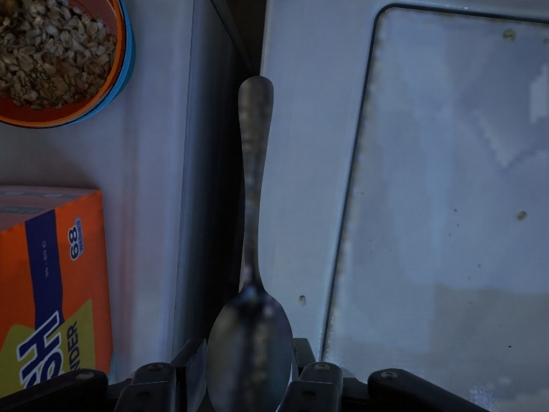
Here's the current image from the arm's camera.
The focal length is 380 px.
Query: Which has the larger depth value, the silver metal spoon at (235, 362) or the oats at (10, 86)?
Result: The oats.
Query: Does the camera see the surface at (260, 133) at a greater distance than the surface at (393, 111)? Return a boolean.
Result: False
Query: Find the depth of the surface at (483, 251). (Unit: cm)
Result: 33.7 centimeters.
